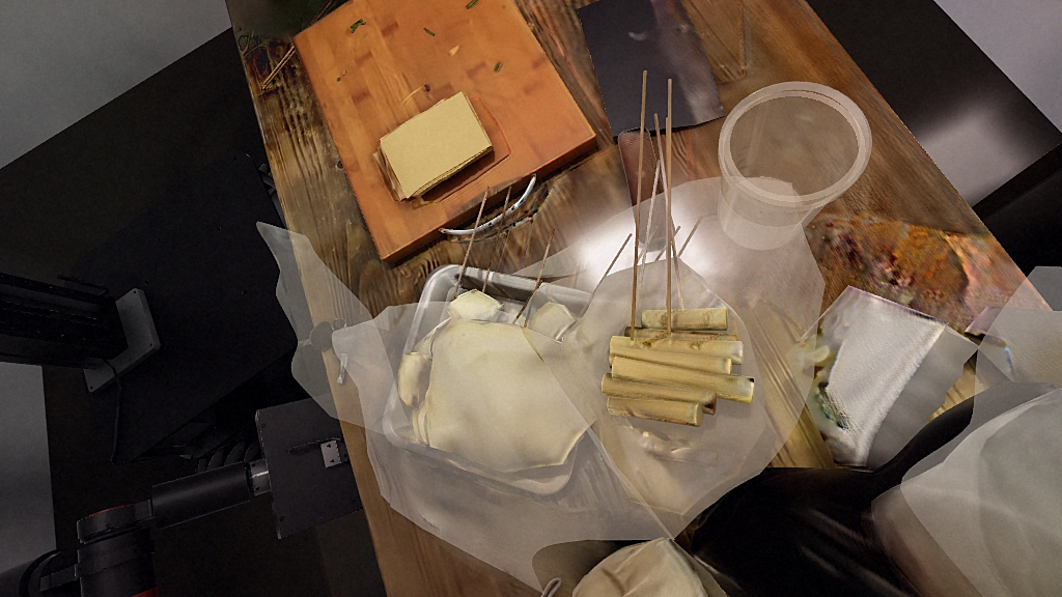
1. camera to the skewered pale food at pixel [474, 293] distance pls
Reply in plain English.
Depth: 19.0 inches.
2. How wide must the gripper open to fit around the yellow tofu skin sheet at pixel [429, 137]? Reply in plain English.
The yellow tofu skin sheet at pixel [429, 137]: about 4.0 inches.
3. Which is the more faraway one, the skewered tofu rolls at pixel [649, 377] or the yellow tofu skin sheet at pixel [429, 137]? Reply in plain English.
the yellow tofu skin sheet
